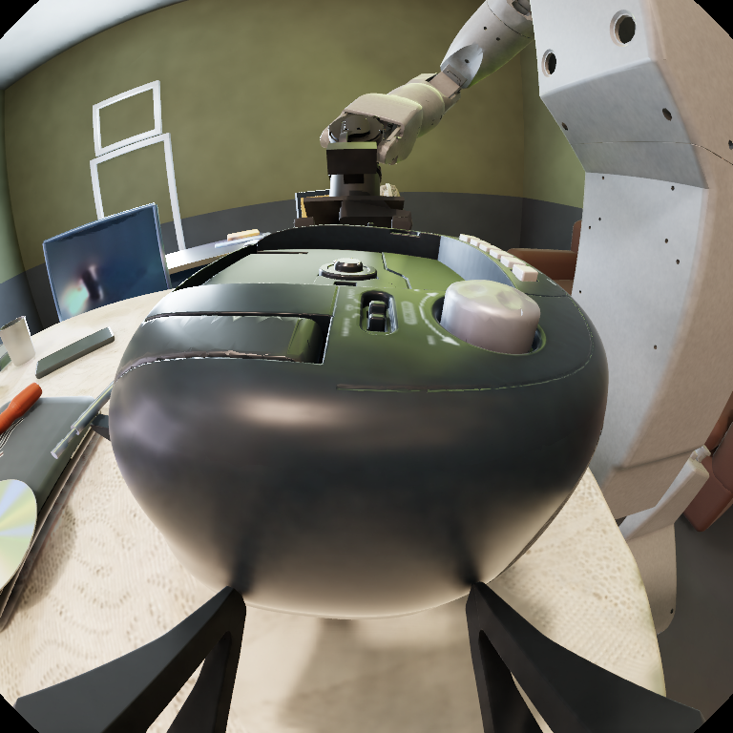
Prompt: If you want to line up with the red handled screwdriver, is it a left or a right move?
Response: Left.

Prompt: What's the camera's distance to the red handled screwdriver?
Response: ~224mm.

